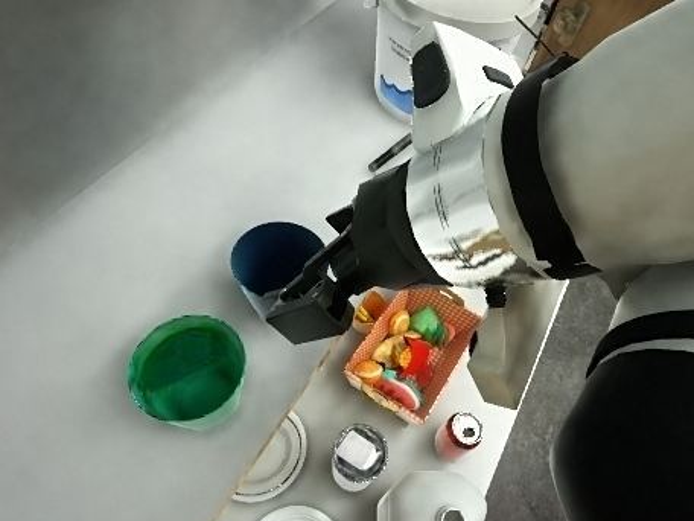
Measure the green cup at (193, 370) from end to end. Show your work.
True span ≈ 8.2 cm
Opposite edges: (132, 355), (243, 383)
Span in the image = √((243 - 132)² + (383 - 355)²) = 114 px
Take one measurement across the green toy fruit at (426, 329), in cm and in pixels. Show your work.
True span ≈ 9.0 cm
Opposite edges: (416, 314), (440, 350)
Span in the image = √((440 - 416)² + (350 - 314)²) = 43 px
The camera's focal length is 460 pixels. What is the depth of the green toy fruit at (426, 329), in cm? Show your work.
Depth = focal length · true span / span in the image = 460 · 9.0 / 43 = 96.3 cm
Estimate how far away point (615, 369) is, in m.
0.16
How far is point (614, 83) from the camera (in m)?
0.14
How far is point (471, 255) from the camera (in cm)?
20.3
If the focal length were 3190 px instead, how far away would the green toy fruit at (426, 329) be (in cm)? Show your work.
Depth = focal length · true span / span in the image = 3190 · 9.0 / 43 = 667.7 cm
